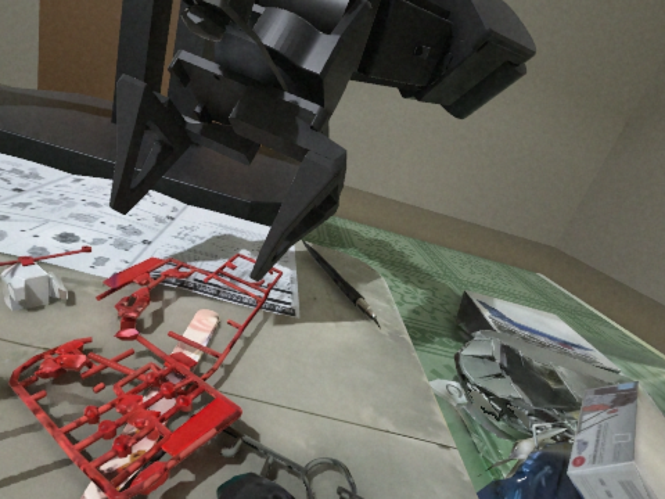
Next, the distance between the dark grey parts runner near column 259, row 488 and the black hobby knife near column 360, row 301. roughly 18.3 cm
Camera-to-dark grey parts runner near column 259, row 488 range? Looks like 11.8 cm.
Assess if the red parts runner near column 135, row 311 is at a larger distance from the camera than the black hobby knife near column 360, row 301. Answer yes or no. no
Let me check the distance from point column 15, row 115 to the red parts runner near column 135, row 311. Around 50.5 cm, point to point.
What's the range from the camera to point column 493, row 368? Somewhere near 58.6 cm.
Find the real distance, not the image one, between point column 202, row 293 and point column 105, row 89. About 192.1 cm.
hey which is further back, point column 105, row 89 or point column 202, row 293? Probably point column 105, row 89.
